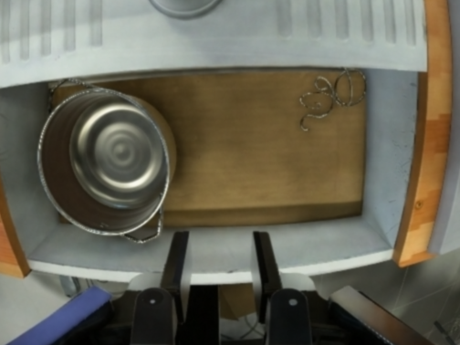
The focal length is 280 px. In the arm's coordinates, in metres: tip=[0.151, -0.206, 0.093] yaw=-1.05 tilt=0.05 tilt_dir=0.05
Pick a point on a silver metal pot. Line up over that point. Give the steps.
Silver metal pot: at (127, 163)
Where the gripper would land: (217, 162)
Offset right in the picture ~ -0.090 m
Offset up in the picture ~ -0.004 m
Picture right, in the arm's axes = (cos(yaw), sin(yaw)) = (cos(-1.05), sin(-1.05)) = (0.498, -0.867)
Picture up, in the arm's axes = (-sin(yaw), cos(yaw)) = (0.867, 0.498)
Move = offset right * picture right + offset up * picture up = -0.090 * (0.498, -0.867) + (-0.004) * (0.867, 0.498) = (-0.048, 0.076) m
New position = tip + move = (0.151, -0.206) + (-0.048, 0.076) = (0.103, -0.130) m
Length of the move = sqrt((-0.048)**2 + 0.076**2) = 0.090 m
Already lined up (within 0.02 m)? 0.090 >= 0.02, so no
